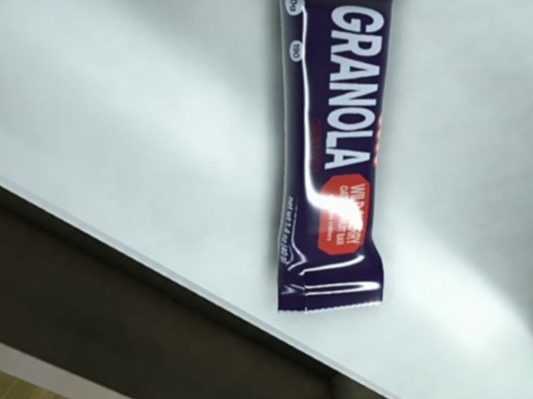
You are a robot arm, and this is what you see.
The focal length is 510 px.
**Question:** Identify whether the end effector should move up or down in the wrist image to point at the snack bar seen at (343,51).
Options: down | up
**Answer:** up

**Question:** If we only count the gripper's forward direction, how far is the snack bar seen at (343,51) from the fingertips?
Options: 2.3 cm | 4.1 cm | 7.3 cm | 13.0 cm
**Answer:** 7.3 cm

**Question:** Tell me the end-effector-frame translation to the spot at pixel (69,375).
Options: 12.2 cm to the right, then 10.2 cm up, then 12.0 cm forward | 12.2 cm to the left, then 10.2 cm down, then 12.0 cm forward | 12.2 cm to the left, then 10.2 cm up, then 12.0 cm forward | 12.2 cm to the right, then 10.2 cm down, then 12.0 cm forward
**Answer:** 12.2 cm to the left, then 10.2 cm down, then 12.0 cm forward

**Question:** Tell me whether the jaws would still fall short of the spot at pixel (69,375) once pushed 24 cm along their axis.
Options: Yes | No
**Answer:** No

